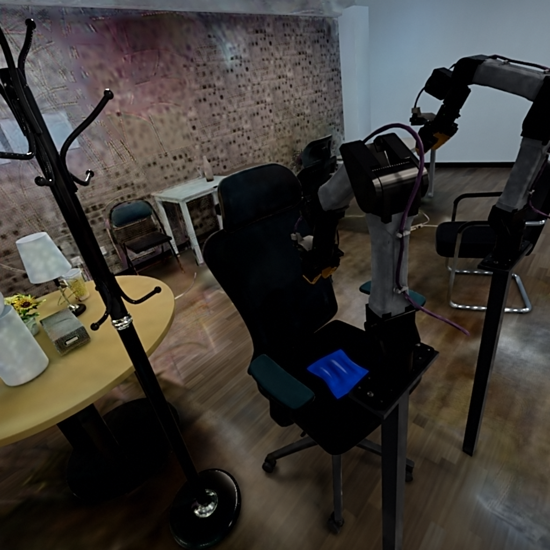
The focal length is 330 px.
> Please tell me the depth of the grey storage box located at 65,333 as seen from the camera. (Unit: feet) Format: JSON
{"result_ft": 4.2}
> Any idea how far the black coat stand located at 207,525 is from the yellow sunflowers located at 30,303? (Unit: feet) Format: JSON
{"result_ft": 3.9}
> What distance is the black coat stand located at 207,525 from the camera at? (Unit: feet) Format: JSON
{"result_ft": 4.4}
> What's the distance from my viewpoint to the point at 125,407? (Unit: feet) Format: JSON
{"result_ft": 6.5}
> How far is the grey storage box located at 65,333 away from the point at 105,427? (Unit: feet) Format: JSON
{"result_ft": 1.4}
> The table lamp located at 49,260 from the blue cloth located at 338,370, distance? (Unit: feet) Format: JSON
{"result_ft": 4.2}
